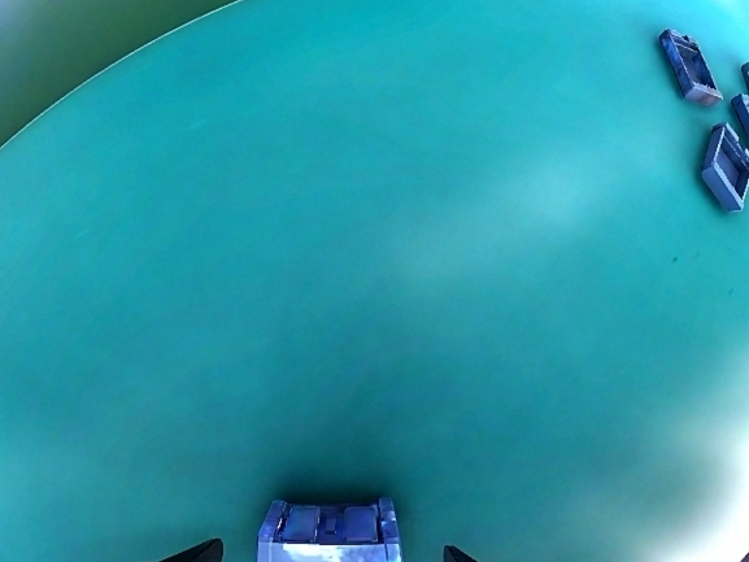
<question>The small rectangular block at (356, 517): nearer than 3 centimeters to the end effector's fingertips? (Y/N)</question>
<answer>Y</answer>
<question>Which is nearer to the fingertips of the gripper, the surface at (584, 270) or the surface at (214, 55)?</question>
<answer>The surface at (584, 270) is the closer one.</answer>
<question>State the lateral offset of the surface at (417, 301) with respect to the gripper tips. Measure in centimetres.</question>
<answer>Probably 2.9 centimeters to the right.</answer>
<question>Relative to the claw's center line in the wrist camera, how far up or down is the surface at (417, 301), in centimetres?</question>
<answer>A correction of 8.0 centimeters up.</answer>
<question>tcp to the surface at (417, 301) along the approach axis, how far
Measure in centimetres.</question>
<answer>Something like 2.6 centimeters.</answer>
